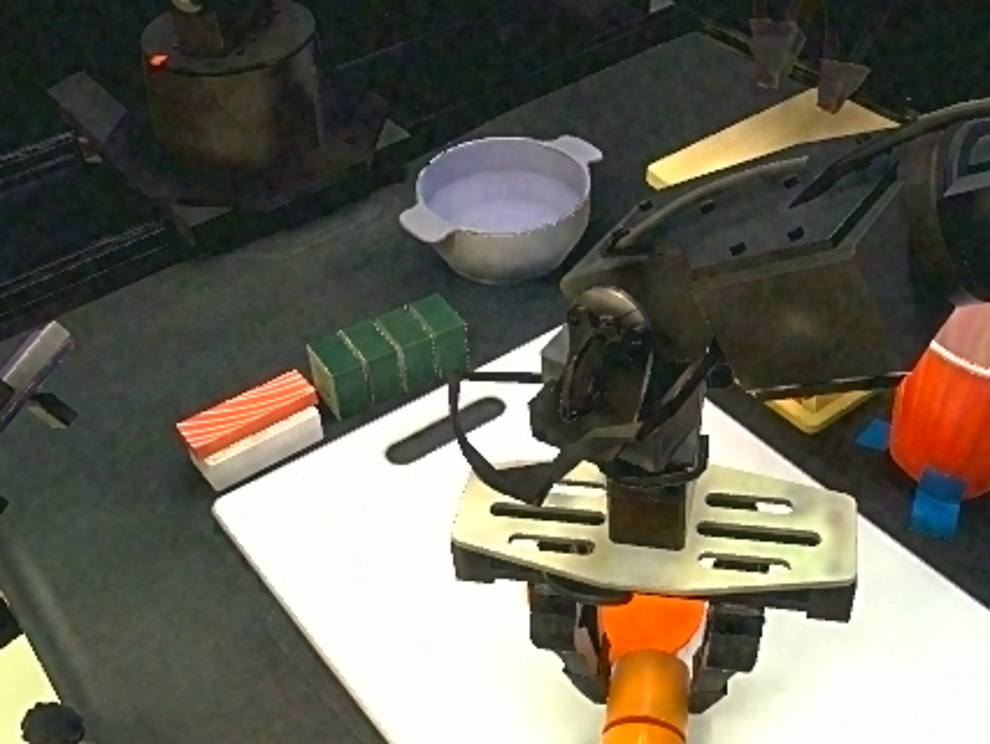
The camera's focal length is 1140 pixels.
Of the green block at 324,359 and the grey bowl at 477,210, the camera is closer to the green block.
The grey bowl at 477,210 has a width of 12.1 centimeters.
